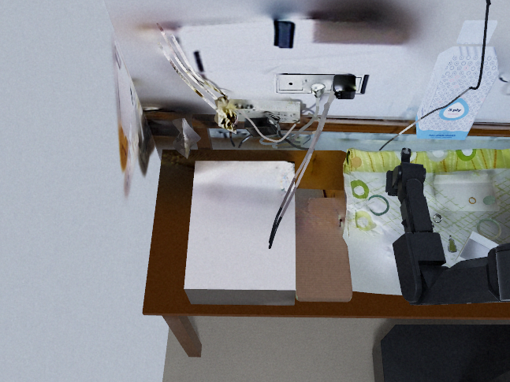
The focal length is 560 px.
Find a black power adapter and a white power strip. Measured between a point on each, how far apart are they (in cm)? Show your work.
Black power adapter: pixel (344, 91), depth ≈ 161.2 cm
White power strip: pixel (255, 108), depth ≈ 171.2 cm
Offset across the image ≈ 25.8 cm
Depth offset = 171.2 - 161.2 = 10.0 cm
Distance = sqrt(offset across the image^2 + depth offset^2) = sqrt(25.8^2 + 10.0^2) = 27.7 cm
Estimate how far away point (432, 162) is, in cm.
183.0
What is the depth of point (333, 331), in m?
2.33
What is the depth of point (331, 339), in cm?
231.0
